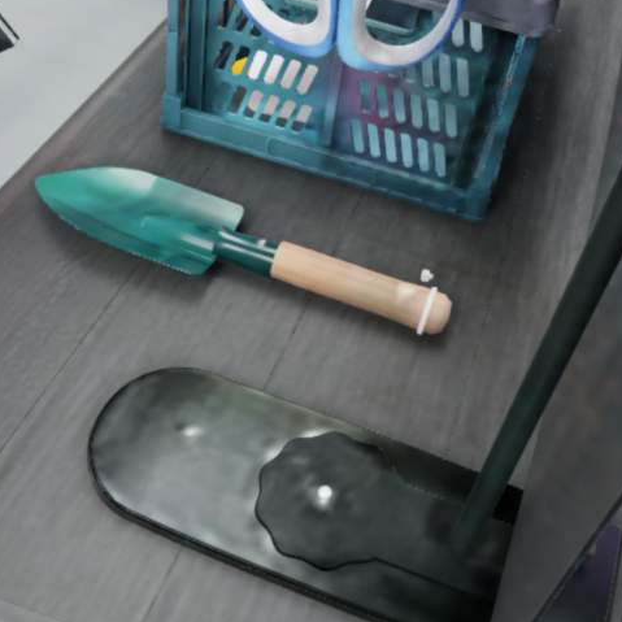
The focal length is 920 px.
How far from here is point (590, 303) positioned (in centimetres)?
25.9

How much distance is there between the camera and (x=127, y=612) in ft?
1.116

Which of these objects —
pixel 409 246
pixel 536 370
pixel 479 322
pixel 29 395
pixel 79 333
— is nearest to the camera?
pixel 536 370

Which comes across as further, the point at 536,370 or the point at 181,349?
the point at 181,349

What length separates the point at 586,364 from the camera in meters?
0.337

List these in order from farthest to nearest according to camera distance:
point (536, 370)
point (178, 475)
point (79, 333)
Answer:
point (79, 333), point (178, 475), point (536, 370)

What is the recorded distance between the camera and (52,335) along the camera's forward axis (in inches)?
16.63

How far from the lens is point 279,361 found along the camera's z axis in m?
0.429

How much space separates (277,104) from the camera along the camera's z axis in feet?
1.734

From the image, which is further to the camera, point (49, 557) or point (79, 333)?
point (79, 333)

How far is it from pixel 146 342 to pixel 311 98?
0.544 feet

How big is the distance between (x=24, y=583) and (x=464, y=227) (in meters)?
0.292

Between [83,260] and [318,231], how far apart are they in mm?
122

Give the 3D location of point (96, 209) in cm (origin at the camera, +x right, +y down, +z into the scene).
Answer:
(-10.8, -5.1, 46.9)

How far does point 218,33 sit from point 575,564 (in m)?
0.348

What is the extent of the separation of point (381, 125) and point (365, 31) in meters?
0.241

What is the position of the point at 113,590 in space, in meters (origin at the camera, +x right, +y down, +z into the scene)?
(-0.072, 0.102, 0.345)

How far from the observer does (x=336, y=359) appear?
434mm

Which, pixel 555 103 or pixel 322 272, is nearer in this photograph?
pixel 322 272

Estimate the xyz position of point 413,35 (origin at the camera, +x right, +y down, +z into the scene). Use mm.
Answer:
(50, -135, 449)

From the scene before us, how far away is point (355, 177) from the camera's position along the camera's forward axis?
518mm

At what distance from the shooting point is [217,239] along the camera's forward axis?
1.491ft

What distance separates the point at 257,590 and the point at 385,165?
0.833 feet
